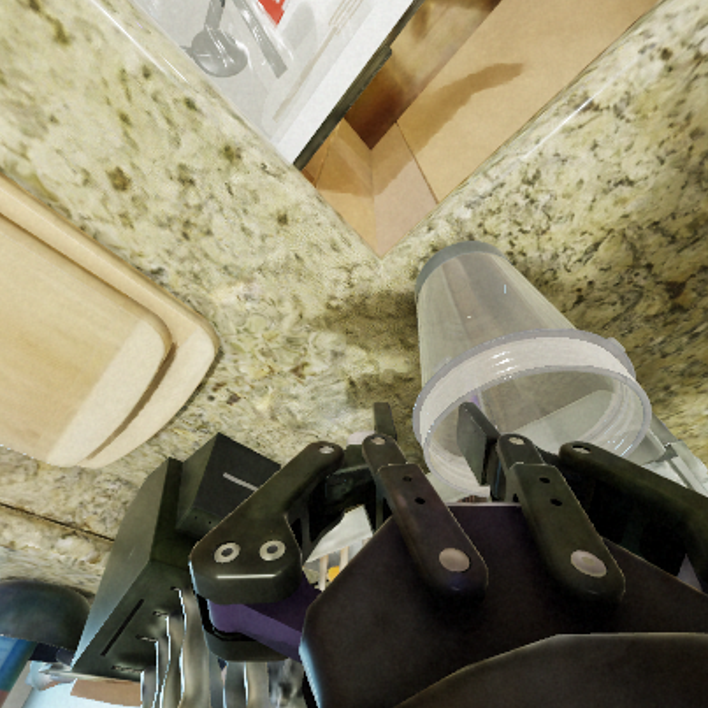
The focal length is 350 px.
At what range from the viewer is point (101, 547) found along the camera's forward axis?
41.1cm

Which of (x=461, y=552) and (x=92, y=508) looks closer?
(x=461, y=552)

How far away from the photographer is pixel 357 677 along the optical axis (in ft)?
0.16

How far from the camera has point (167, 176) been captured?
24.4 centimetres

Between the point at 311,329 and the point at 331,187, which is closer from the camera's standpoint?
the point at 311,329

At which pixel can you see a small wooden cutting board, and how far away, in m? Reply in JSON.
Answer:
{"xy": [60, 352], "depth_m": 0.296}

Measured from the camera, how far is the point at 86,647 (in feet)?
0.87

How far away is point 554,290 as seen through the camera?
291 millimetres

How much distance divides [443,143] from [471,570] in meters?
0.52

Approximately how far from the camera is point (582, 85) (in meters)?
0.22

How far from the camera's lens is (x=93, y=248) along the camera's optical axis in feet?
0.86

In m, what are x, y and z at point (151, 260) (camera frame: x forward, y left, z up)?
(0.281, 0.162, 0.072)

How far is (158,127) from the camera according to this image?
0.746 ft

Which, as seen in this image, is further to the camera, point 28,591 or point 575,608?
point 28,591

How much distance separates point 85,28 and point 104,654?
440mm

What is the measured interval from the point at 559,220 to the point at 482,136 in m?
0.18

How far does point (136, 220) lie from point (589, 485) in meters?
0.31

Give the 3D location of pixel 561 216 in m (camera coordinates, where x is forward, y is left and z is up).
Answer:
(0.257, -0.144, 0.093)
